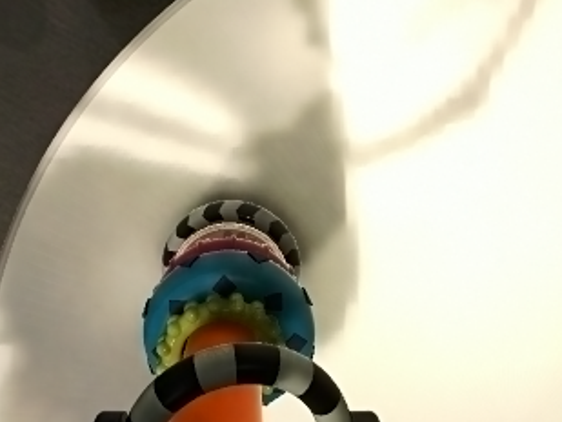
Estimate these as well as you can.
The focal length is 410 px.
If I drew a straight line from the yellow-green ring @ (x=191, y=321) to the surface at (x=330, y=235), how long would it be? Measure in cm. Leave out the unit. 15.8
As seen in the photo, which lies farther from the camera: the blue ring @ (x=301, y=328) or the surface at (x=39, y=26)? surface at (x=39, y=26)
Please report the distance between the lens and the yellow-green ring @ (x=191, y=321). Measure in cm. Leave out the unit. 20.6
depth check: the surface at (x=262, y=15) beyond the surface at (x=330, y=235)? no
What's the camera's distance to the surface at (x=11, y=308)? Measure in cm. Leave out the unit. 32.8
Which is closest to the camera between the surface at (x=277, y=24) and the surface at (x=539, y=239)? surface at (x=277, y=24)
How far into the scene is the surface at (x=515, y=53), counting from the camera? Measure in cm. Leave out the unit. 31.0
